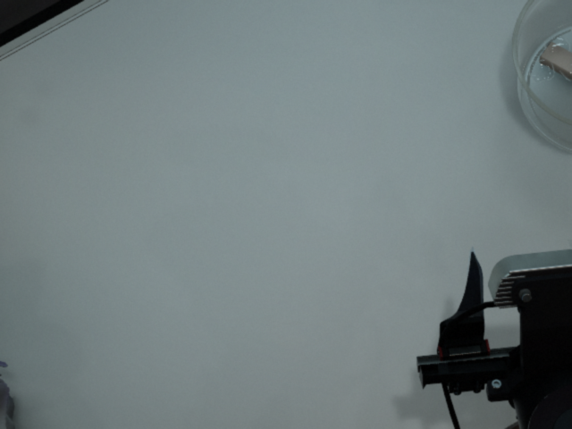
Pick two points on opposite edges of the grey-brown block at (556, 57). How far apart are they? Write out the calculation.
Actual size: about 2.3 cm
Opposite edges: (545, 49), (566, 64)
Apparent size = sqrt((566 - 545)^2 + (64 - 49)^2) = 26 px
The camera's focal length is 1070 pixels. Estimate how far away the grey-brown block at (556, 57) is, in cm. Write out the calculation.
Distance from the camera = focal length * actual size / apparent size = 1070 * 2.3 / 26 = 94.7 cm
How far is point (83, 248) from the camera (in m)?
0.965
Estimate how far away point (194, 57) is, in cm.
101.1
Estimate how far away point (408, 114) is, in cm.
95.6
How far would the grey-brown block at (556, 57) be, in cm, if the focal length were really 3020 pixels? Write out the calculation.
Distance from the camera = focal length * actual size / apparent size = 3020 * 2.3 / 26 = 267.2 cm
